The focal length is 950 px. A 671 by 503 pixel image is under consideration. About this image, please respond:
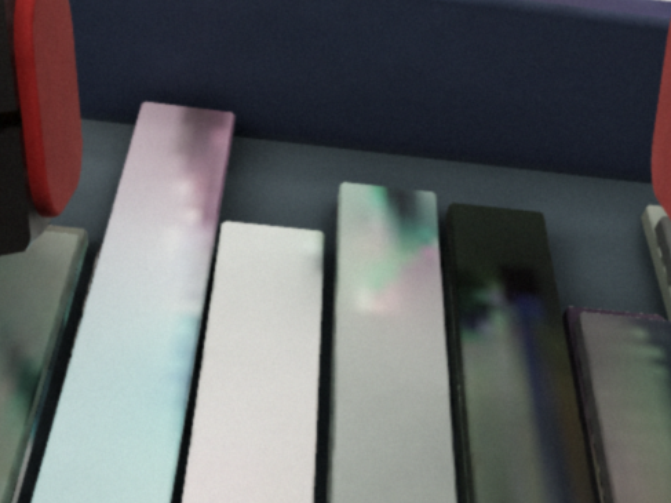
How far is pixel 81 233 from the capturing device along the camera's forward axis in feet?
0.727

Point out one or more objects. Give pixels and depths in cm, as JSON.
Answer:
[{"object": "pale cyan bar", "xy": [95, 465], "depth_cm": 17.7}]

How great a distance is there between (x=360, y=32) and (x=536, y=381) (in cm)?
9.6

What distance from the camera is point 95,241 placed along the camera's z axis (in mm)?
227

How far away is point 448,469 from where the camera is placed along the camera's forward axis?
186 mm

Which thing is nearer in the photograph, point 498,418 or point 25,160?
point 25,160

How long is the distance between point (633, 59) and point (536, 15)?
2.9cm

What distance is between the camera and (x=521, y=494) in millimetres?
184

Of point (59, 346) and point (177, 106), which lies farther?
point (177, 106)

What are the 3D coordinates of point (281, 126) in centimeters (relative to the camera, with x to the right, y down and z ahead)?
(-1.4, -3.4, 25.6)

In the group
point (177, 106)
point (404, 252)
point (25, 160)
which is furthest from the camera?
point (177, 106)

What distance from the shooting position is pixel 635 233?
25.3 cm

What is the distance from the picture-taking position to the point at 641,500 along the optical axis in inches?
7.33

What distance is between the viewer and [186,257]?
0.702 ft

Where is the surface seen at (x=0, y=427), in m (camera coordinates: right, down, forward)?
(-0.063, 0.033, 0.180)

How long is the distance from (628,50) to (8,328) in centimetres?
16.1

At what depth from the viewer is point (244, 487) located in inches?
6.99

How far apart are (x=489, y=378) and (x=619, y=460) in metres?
0.031
